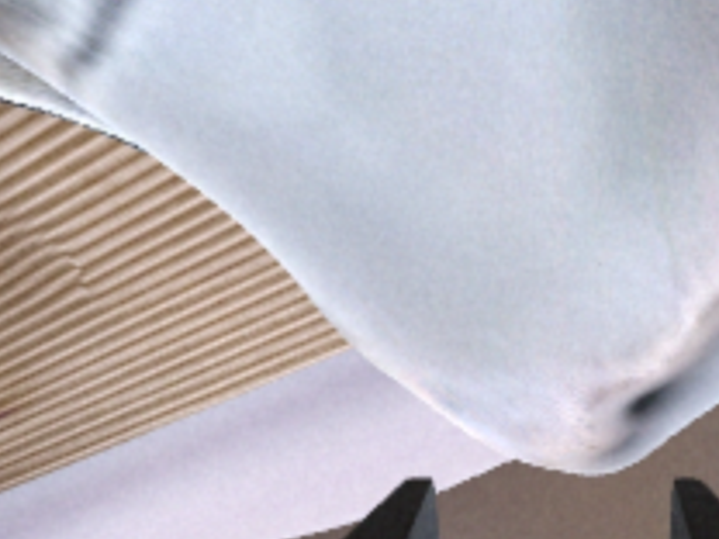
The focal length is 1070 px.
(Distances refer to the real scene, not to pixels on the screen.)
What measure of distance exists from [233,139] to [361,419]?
0.250m

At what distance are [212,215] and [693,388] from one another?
0.626ft

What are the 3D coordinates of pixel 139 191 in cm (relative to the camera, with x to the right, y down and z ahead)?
(-7.5, -2.7, 39.7)

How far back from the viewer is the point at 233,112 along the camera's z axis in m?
0.229

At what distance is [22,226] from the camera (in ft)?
1.381

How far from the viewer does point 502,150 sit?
21.4cm

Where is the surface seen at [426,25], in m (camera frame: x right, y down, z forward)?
(0.013, -0.044, 0.196)

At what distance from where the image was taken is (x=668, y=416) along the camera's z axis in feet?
0.999

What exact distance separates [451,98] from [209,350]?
272mm

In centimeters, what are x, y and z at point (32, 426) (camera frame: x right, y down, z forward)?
(-14.5, 7.2, 51.8)

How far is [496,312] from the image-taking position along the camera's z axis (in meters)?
0.256

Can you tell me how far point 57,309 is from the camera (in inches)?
17.89

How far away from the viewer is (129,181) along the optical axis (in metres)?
0.394

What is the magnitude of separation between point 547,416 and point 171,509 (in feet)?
0.988

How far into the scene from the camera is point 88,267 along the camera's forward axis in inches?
17.04

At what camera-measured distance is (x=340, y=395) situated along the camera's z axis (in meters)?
0.463
